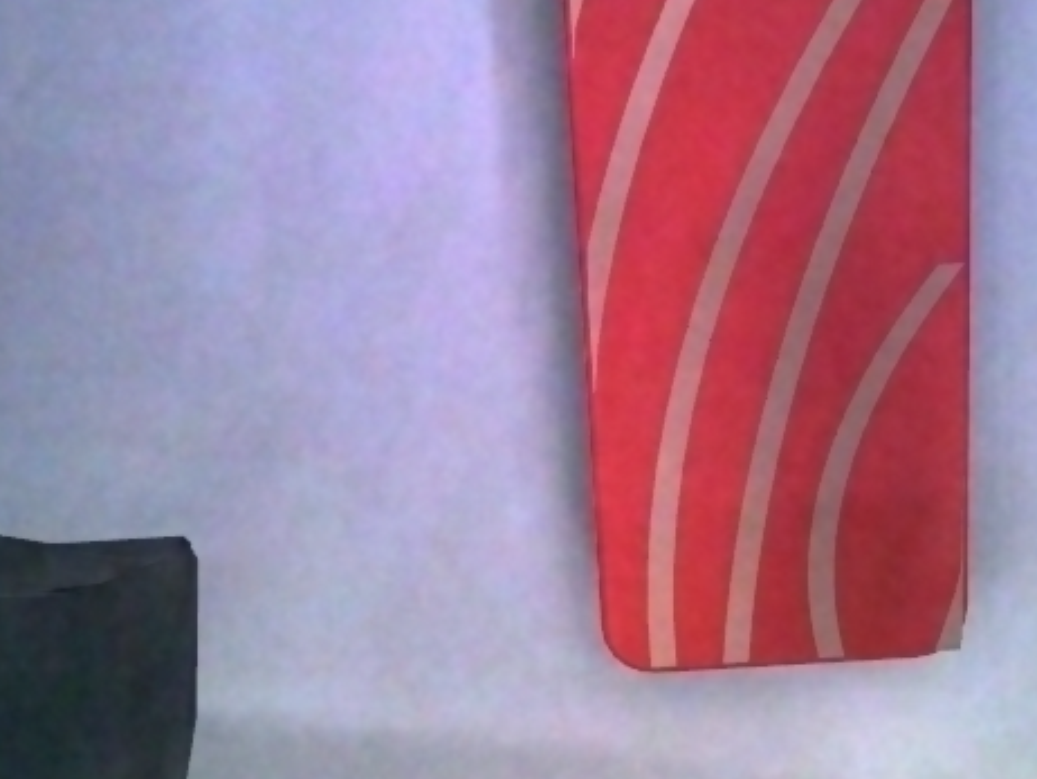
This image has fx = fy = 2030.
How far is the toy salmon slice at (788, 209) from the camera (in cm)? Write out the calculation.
True span: about 2.6 cm
Edge pixels: (575, 209), (969, 209)
Span in the image = 969 - 575 = 394 px
Depth = focal length * true span / span in the image = 2030 * 2.6 / 394 = 13.4 cm
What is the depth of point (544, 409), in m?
0.153
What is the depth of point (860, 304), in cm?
13.7
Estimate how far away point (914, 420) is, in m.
0.140
